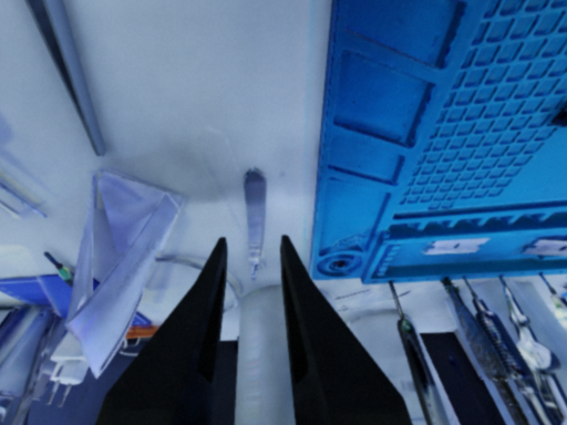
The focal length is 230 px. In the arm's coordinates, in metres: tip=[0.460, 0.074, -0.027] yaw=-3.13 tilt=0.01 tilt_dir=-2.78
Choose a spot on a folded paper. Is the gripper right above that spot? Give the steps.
Folded paper: at (129, 208)
Where the gripper would land: (253, 208)
Gap right in the image ~ -0.080 m
Gap up in the image ~ 0.000 m
Image right, in the arm's axes = (cos(yaw), sin(yaw)) = (cos(-3.13), sin(-3.13)) = (-1.000, -0.012)
Image up, in the arm's axes = (-sin(yaw), cos(yaw)) = (0.012, -1.000)
Move = gap right * image right + gap up * image up = -0.080 * (-1.000, -0.012) + 0.000 * (0.012, -1.000) = (0.080, 0.001) m
New position = tip + move = (0.460, 0.074) + (0.080, 0.001) = (0.540, 0.075) m
Distance to move = sqrt(0.080**2 + 0.001**2) = 0.080 m
Lined up (within 0.02 m)? 0.080 >= 0.02, so no
